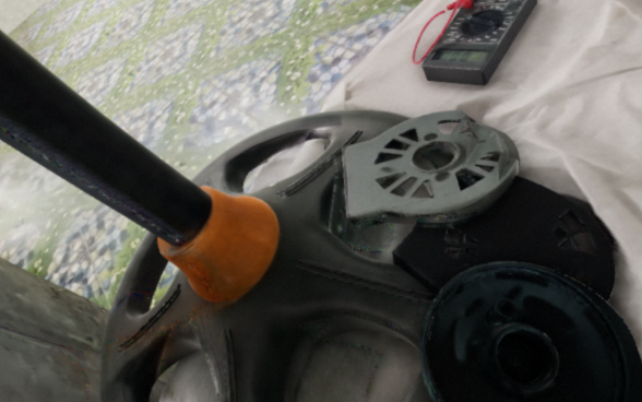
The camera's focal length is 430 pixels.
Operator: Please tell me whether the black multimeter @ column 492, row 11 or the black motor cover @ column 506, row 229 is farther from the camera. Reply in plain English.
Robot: That would be the black multimeter.
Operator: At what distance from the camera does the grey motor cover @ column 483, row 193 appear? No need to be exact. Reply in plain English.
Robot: Maybe 0.31 m.
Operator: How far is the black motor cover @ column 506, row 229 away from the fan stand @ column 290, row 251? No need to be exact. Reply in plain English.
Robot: Close to 0.16 m.
